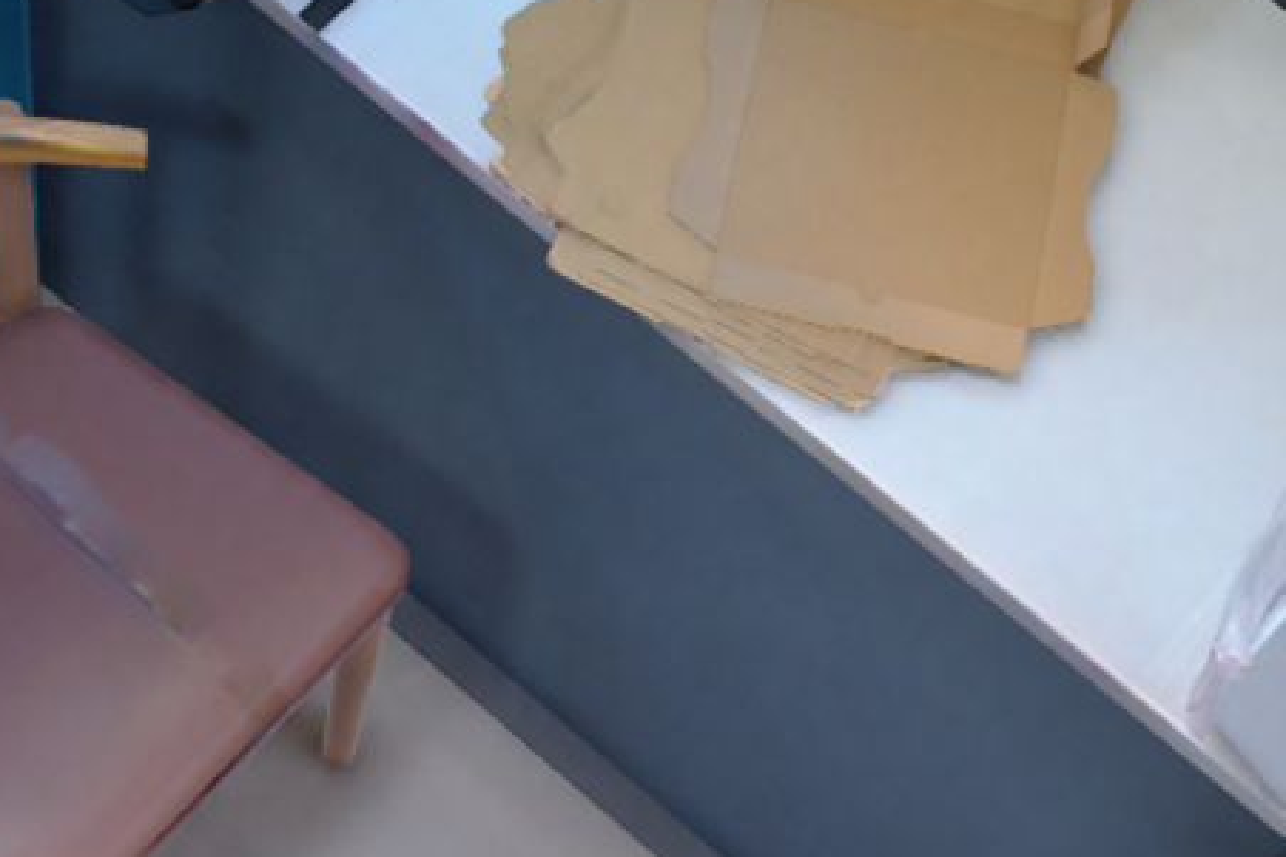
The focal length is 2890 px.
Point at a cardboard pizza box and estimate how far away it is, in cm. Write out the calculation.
Position in the image: (843, 175)
Opposite edges: (711, 91), (1112, 149)
Span in the image = sqrt((1112 - 711)**2 + (149 - 91)**2) = 405 px
Real span ~ 30.8 cm
Depth = focal length * real span / span in the image = 2890 * 30.8 / 405 = 219.8 cm
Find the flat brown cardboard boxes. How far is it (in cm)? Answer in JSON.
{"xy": [652, 126], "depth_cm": 215.3}
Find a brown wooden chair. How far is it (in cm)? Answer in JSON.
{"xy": [78, 650], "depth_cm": 232.4}
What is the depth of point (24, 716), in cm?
229.7
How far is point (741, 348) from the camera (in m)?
2.088
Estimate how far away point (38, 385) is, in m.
2.418
